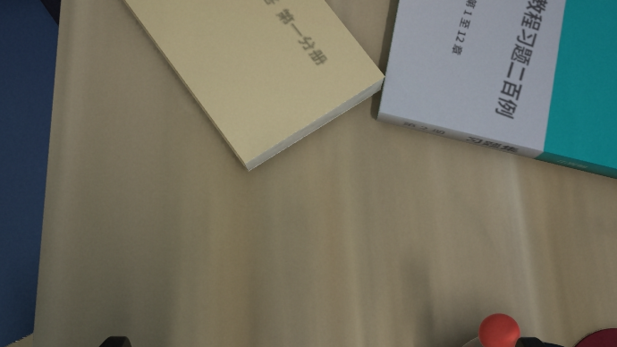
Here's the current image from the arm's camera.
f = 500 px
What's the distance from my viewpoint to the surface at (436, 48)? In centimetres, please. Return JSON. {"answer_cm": 40.5}
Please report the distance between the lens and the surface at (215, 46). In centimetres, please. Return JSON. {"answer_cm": 40.4}
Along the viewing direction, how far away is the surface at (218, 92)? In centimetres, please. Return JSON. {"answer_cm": 39.4}
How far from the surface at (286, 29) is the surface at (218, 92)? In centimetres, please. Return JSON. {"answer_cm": 7.6}
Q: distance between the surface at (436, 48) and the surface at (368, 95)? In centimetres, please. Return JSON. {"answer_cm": 6.6}
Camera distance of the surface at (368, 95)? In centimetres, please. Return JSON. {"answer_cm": 41.3}
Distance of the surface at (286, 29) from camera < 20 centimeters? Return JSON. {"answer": false}
